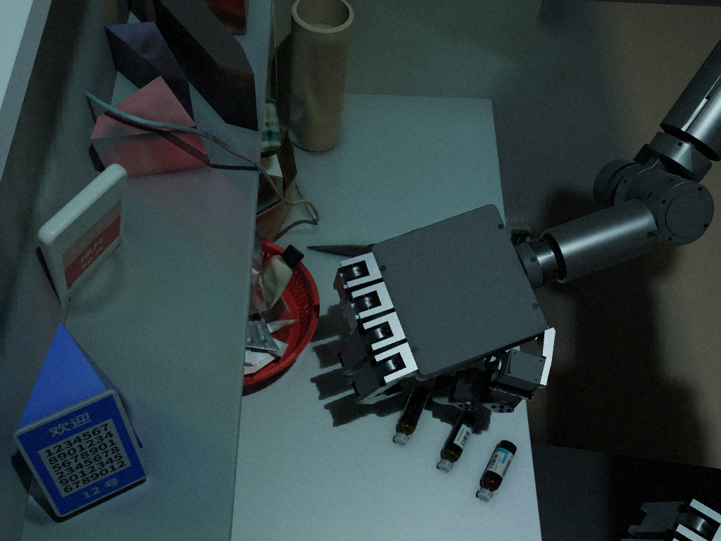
Next, the distance between the blue sign stand located at x=72, y=452 and the beige tube located at x=322, y=110. Report lengths in mm. Reply in plain English.
=> A straight line from the blue sign stand located at x=72, y=452 to the beige tube located at x=322, y=110 would be 556 mm long.
the depth at the blue sign stand located at x=72, y=452 in mm? Reply in plain English.
=> The blue sign stand located at x=72, y=452 has a depth from the camera of 554 mm.
Of the spot at x=412, y=258 and the dark glass vial located at x=415, y=413, is the latter farther from the camera?
=> Yes
From the dark glass vial located at x=415, y=413, how far is the spot at x=379, y=63 in mm? Reply in plain English.
=> Measured point to point, the dark glass vial located at x=415, y=413 and the spot at x=379, y=63 are 455 mm apart.
What is the depth value of the spot at x=578, y=189 in mm? Reply in plain English.
=> From where the picture was taken, the spot at x=578, y=189 is about 2095 mm away.
What's the z-distance of the spot at x=65, y=339 from the camera in mm? Reply in plain English.
=> The estimated depth of the spot at x=65, y=339 from the camera is 545 mm.
What's the camera's distance to the spot at x=118, y=454 in mm? Reply in plain English.
=> Relative to the camera, the spot at x=118, y=454 sits at a depth of 576 mm.
